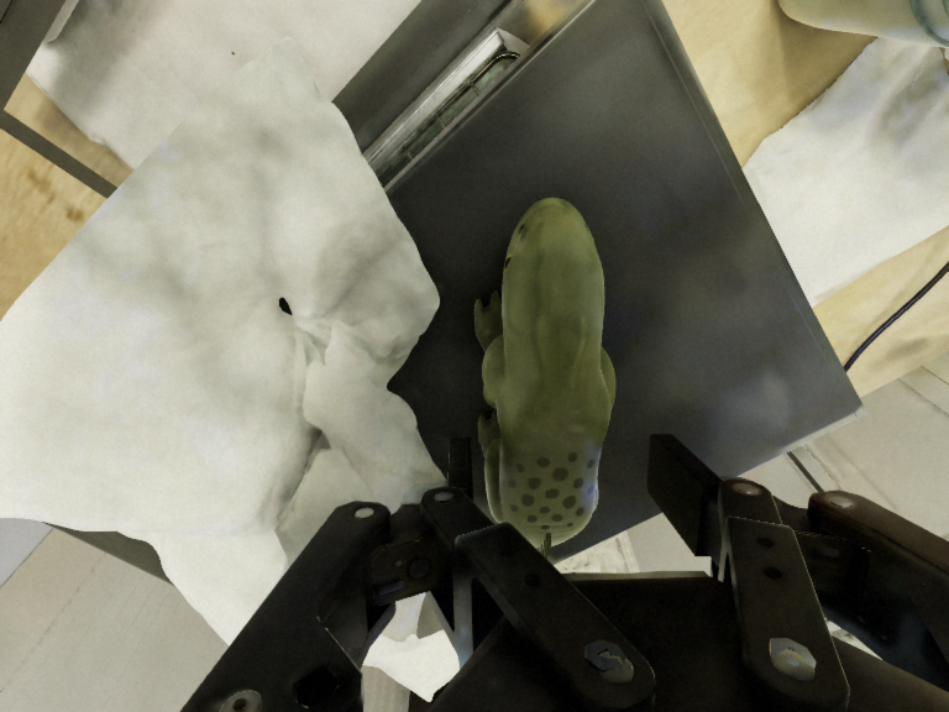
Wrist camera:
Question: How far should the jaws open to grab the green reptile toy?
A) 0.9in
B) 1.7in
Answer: B

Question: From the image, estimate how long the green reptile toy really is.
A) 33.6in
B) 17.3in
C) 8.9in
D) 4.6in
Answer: D

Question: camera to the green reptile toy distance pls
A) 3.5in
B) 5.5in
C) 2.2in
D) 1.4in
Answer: B

